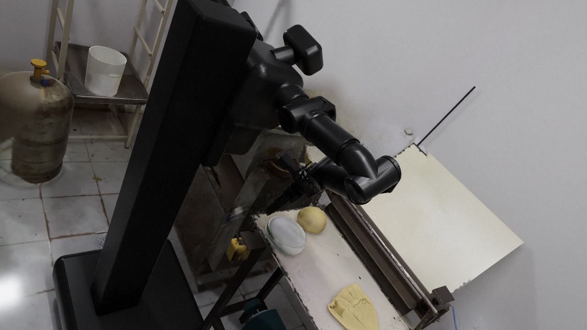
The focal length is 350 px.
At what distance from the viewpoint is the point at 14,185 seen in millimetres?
2064

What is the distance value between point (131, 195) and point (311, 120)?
26.59 inches

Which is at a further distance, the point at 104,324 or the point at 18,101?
the point at 18,101

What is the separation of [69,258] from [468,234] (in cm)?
179.2

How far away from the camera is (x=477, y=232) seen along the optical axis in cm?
141.6

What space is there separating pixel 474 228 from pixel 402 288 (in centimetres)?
41.9

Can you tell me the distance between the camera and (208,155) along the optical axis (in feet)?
3.784

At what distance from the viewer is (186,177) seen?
1199 millimetres

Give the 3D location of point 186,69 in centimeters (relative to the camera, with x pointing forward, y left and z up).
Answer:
(90.8, 27.6, 24.6)

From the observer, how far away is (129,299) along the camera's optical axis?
5.146 feet

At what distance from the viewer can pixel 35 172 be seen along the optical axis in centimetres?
205.0

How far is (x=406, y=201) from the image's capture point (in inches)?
61.19

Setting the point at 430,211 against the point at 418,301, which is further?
the point at 430,211

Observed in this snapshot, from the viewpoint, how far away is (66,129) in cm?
203.1

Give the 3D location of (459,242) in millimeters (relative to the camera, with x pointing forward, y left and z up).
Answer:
(1418, -668, -313)

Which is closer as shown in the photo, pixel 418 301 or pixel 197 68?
pixel 197 68

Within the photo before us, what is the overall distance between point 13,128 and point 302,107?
5.585 feet
